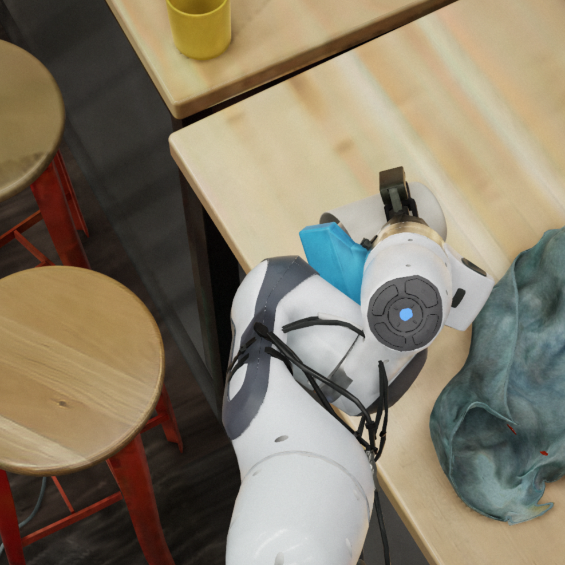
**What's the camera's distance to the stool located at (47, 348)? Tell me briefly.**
Close to 7.1 feet.

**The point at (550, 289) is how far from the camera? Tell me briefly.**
Maybe 5.8 feet.

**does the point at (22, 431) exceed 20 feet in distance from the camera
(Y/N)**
N.

